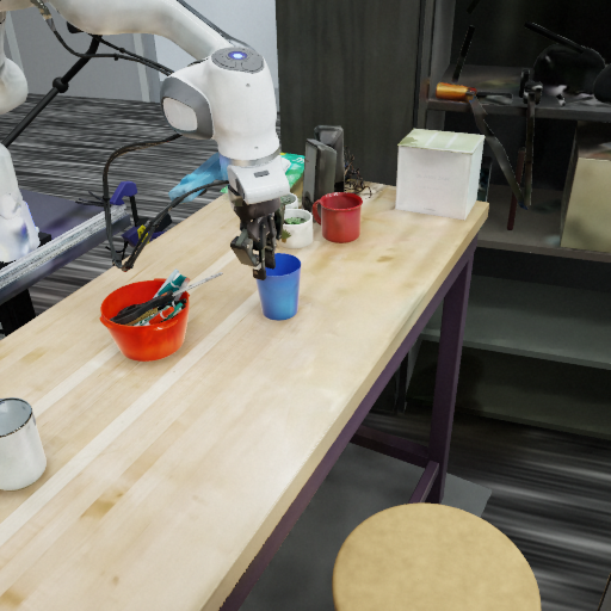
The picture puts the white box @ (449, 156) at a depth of 140.9 cm.
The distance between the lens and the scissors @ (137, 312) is 105.2 cm.
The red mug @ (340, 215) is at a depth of 135.3 cm.
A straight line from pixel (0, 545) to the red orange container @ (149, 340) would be 35.5 cm long.
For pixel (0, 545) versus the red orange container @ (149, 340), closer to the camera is pixel (0, 545).
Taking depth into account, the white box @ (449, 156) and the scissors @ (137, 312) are 74.2 cm apart.
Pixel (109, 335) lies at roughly 113.4 cm from the camera.
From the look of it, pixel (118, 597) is 72.1 cm from the camera.
